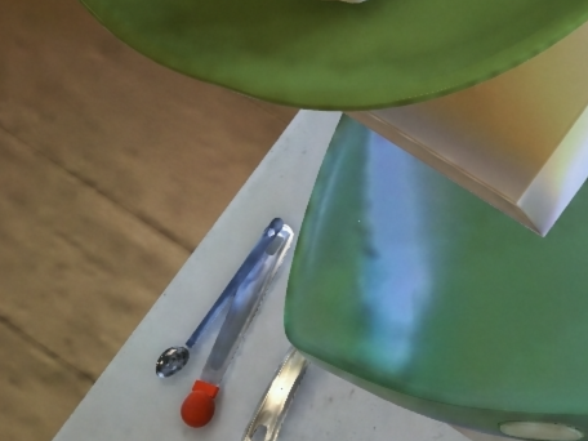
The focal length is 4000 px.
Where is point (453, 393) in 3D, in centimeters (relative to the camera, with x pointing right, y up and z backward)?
(7.7, -8.4, -193.8)

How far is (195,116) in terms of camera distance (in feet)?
11.182

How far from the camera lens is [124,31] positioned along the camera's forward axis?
1.556 meters

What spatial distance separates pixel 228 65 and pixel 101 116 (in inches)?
75.22

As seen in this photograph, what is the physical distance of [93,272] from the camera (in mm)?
3382

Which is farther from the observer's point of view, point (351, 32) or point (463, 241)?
point (463, 241)

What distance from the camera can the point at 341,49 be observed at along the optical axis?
60.07 inches

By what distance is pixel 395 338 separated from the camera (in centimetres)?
195.8

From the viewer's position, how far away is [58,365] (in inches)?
132.21

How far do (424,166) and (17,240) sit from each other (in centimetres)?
147.3

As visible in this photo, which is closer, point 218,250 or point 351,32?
point 351,32

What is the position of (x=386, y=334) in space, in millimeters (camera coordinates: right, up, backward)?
(45, -56, -1961)

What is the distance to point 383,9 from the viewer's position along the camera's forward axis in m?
1.526

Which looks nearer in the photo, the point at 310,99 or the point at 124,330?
the point at 310,99

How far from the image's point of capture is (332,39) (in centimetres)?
152.9

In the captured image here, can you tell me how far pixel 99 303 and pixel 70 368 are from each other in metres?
0.061

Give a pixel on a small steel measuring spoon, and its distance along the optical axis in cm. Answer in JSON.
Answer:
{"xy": [243, 272], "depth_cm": 225.2}

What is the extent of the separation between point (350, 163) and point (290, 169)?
0.922 ft
